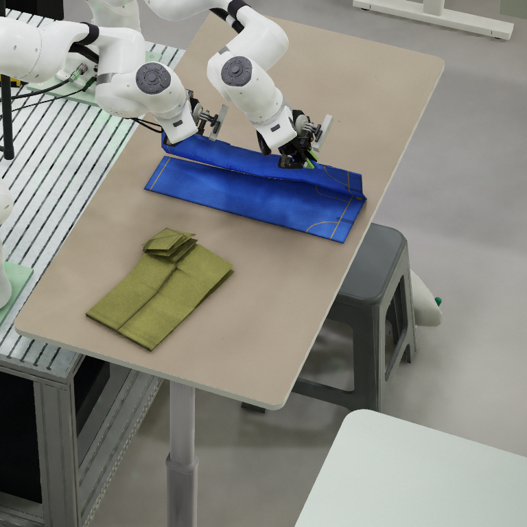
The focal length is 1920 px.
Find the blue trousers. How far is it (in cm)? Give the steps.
Pixel: (318, 208)
Endpoints: (163, 157), (360, 210)
Size in pixels = sqrt((360 - 163)**2 + (210 - 157)**2) = 204 px
True size ~ 46.8 cm
Depth = focal length * true size / size in pixels = 1920 * 46.8 / 204 = 440.5 cm
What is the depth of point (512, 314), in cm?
525.5
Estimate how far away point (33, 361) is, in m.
4.118
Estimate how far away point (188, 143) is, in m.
4.269
